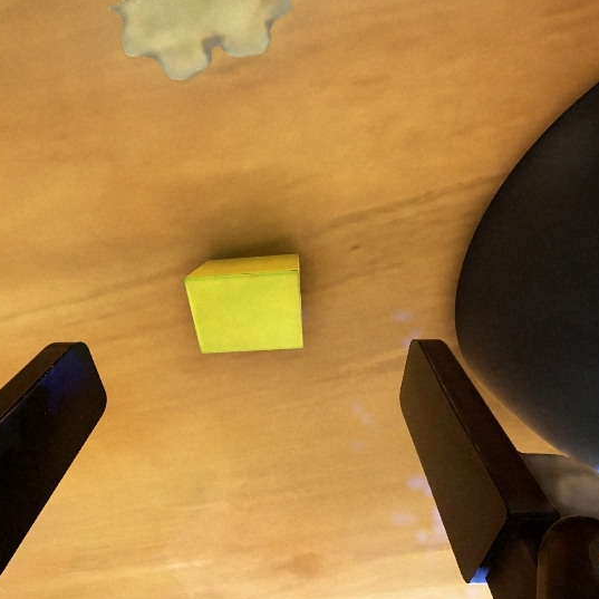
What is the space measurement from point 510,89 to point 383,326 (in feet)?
0.293

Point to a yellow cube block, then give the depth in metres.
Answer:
(231, 293), 0.097 metres

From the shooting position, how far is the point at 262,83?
0.308ft

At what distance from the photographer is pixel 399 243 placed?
0.394ft

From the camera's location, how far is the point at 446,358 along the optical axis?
0.218 feet

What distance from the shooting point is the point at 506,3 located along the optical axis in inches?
3.41

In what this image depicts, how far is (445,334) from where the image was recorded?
14.1cm

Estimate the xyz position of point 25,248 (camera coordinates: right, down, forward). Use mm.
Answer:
(-101, -19, 117)

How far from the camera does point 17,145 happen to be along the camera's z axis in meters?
0.100

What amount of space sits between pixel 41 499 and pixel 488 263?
13.3 centimetres

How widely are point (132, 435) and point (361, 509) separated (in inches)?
5.64

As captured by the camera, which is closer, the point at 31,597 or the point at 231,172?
the point at 231,172

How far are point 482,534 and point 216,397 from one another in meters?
0.127

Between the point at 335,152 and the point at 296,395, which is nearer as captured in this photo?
the point at 335,152

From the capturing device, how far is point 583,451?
0.104 meters

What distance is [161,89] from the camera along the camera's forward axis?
94 millimetres

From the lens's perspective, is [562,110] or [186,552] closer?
[562,110]

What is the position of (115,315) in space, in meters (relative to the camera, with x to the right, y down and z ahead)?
(-0.076, 0.006, 0.132)
